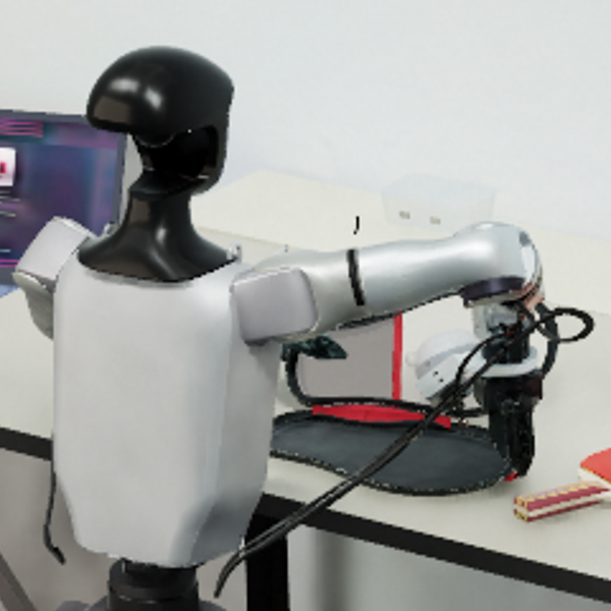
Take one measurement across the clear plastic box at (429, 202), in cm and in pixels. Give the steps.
True size ≈ 13.4 cm
Opposite edges: (379, 194), (493, 213)
Size in pixels = √((493 − 379)² + (213 − 194)²) = 116 px
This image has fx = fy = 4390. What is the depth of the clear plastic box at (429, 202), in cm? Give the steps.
Distance from the camera = focal length × true size / size in pixels = 4390 × 13.4 / 116 = 507.1 cm
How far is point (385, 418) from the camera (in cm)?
454.8
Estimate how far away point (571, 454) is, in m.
4.48
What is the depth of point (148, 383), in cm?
411.9
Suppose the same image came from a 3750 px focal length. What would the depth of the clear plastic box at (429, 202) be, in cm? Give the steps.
Distance from the camera = focal length × true size / size in pixels = 3750 × 13.4 / 116 = 433.2 cm
